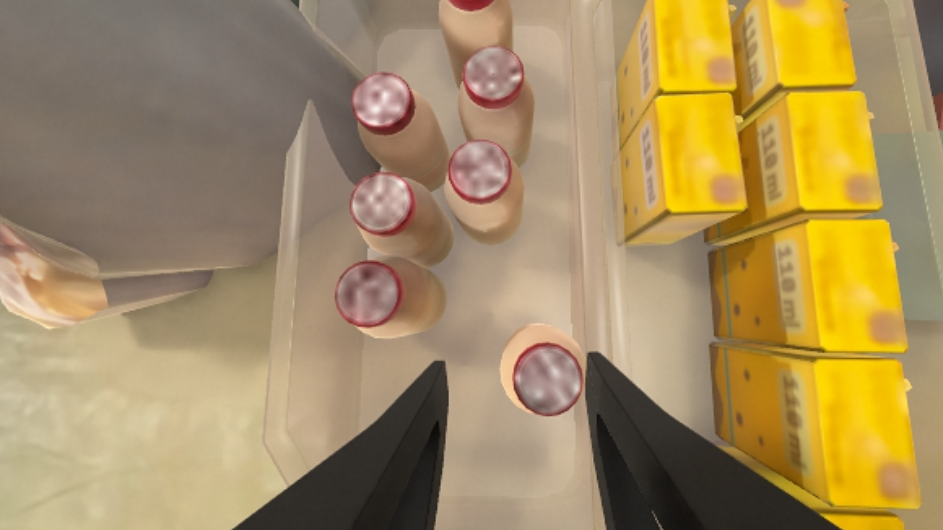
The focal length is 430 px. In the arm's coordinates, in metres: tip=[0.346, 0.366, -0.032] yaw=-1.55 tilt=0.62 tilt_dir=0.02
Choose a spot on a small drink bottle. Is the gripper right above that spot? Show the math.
Small drink bottle: at (538, 353)
Spot straight below the gripper: (515, 354)
Offset right in the picture ≈ 0.009 m
Offset up in the picture ≈ 0.001 m
Picture right, in the arm's axes = (cos(yaw), sin(yaw)) = (cos(-1.55), sin(-1.55)) = (0.021, -1.000)
Picture up, in the arm's axes = (-sin(yaw), cos(yaw)) = (1.000, 0.021)
Move = offset right * picture right + offset up * picture up = 0.009 * (0.021, -1.000) + 0.001 * (1.000, 0.021) = (0.001, -0.009) m
New position = tip + move = (0.346, 0.366) + (0.001, -0.009) = (0.347, 0.357) m
Length of the move = sqrt(0.001^2 + (-0.009)^2) = 0.009 m
Lined up (within 0.02 m)? 0.009 < 0.02, so yes
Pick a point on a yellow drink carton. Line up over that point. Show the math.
Yellow drink carton: at (761, 410)
Spot straight below the gripper: (515, 354)
Offset right in the picture ≈ 0.104 m
Offset up in the picture ≈ -0.026 m
Picture right, in the arm's axes = (cos(yaw), sin(yaw)) = (cos(-1.55), sin(-1.55)) = (0.021, -1.000)
Picture up, in the arm's axes = (-sin(yaw), cos(yaw)) = (1.000, 0.021)
Move = offset right * picture right + offset up * picture up = 0.104 * (0.021, -1.000) + (-0.026) * (1.000, 0.021) = (-0.024, -0.105) m
New position = tip + move = (0.346, 0.366) + (-0.024, -0.105) = (0.322, 0.261) m
Length of the move = sqrt((-0.024)^2 + (-0.105)^2) = 0.108 m
Already lined up (within 0.02 m)? 0.108 >= 0.02, so no
